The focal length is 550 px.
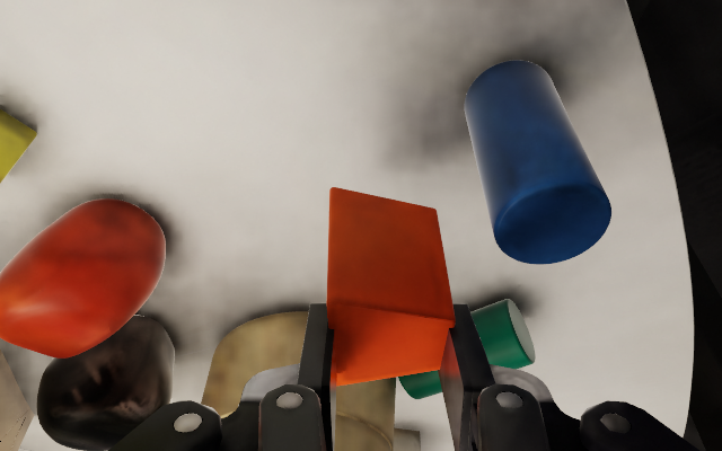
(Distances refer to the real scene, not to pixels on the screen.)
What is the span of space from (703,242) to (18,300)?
1355 millimetres

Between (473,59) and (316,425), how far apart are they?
124mm

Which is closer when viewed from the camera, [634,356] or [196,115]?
[196,115]

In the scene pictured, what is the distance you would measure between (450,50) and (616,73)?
0.055 m

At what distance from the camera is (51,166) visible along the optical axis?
0.204 m

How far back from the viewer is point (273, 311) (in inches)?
10.40

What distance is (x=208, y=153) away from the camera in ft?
0.655

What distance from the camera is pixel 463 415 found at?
0.117 meters

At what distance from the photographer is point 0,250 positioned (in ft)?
0.772

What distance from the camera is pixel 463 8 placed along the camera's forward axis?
163mm

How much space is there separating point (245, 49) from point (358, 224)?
0.070 metres

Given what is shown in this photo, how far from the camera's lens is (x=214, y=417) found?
10.2 cm

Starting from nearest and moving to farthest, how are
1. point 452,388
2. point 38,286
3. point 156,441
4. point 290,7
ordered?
point 156,441
point 452,388
point 290,7
point 38,286

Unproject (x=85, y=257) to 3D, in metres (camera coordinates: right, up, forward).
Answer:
(-0.097, -0.011, 0.193)

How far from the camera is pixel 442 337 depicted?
0.140m

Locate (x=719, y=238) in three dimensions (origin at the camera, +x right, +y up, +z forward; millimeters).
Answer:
(788, -29, 1211)

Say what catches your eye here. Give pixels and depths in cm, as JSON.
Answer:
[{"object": "red block", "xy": [379, 267], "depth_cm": 13.9}, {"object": "blue cylinder block", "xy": [545, 176], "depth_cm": 13.2}, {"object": "red rounded toy", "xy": [85, 268], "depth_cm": 19.2}]

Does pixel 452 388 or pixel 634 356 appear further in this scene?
pixel 634 356
